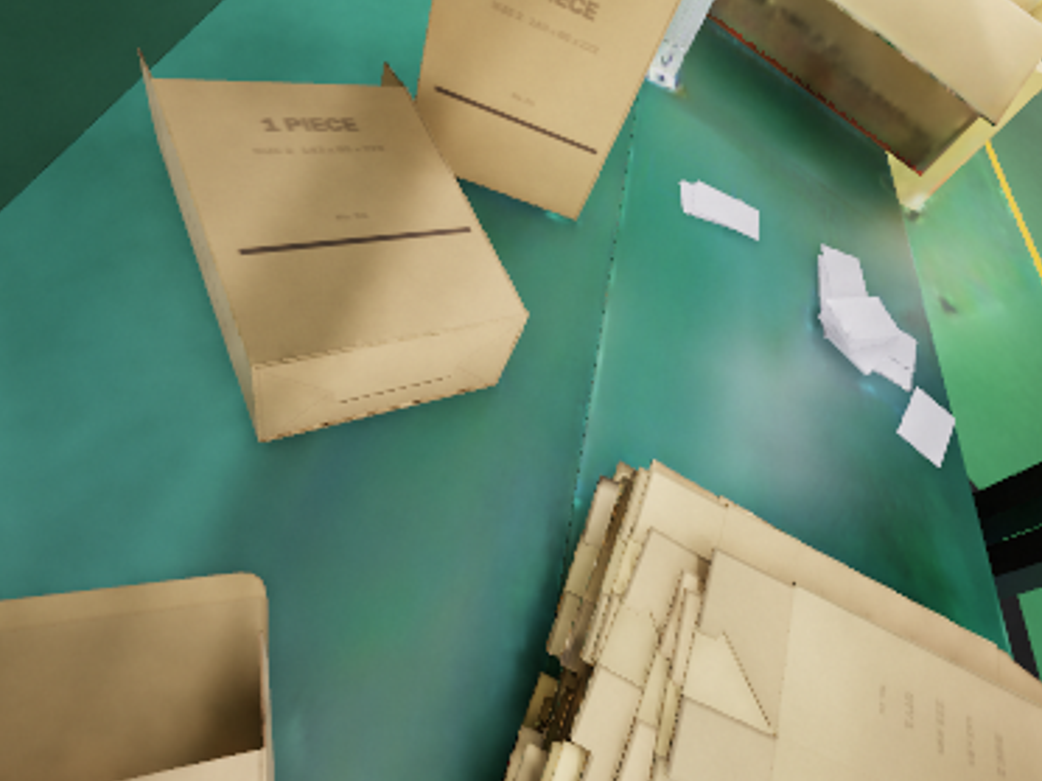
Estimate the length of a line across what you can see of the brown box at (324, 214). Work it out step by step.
Real span ≈ 17.2 cm
Edge pixels: (196, 257), (450, 172)
Span in pixels = sqrt((450 - 196)^2 + (257 - 172)^2) = 268 px
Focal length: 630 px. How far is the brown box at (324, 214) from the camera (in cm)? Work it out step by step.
Distance = focal length * real span / span in pixels = 630 * 17.2 / 268 = 40.4 cm
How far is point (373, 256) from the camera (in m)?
0.386
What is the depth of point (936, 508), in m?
0.595
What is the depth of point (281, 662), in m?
0.338
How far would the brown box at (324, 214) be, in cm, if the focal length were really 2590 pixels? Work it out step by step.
Distance = focal length * real span / span in pixels = 2590 * 17.2 / 268 = 166.2 cm
